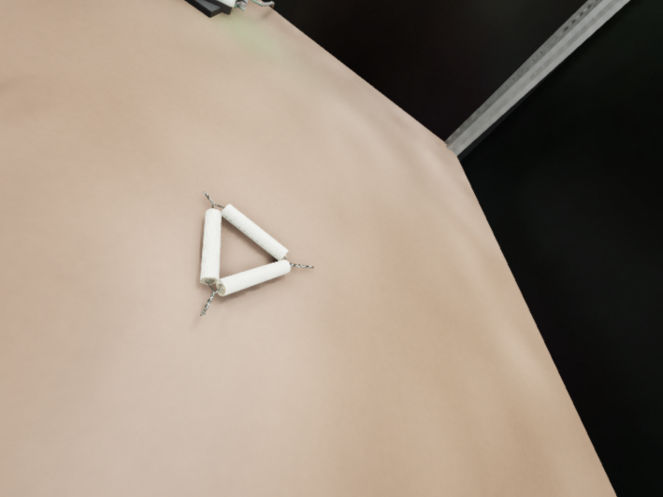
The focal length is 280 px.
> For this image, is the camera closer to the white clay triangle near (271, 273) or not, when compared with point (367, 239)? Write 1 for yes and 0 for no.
1
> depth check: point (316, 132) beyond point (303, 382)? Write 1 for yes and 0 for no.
1
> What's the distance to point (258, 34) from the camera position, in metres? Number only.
0.451
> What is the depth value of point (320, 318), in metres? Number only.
0.206
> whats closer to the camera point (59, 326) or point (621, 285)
point (59, 326)
